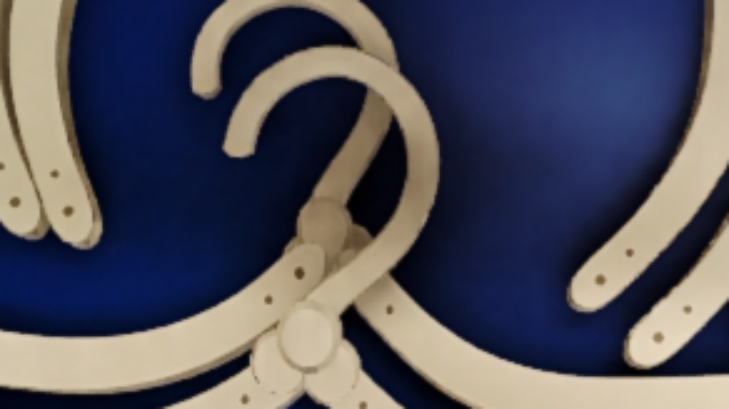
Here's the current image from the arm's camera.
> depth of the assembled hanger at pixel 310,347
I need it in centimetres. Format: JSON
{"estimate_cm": 24.7}
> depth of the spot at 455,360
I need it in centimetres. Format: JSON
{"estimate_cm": 24.8}
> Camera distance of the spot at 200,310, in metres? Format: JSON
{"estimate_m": 0.264}
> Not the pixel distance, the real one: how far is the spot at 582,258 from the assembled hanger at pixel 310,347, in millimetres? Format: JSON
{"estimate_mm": 64}
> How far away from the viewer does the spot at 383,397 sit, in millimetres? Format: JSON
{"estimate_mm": 247}
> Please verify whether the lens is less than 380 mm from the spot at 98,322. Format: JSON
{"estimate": true}
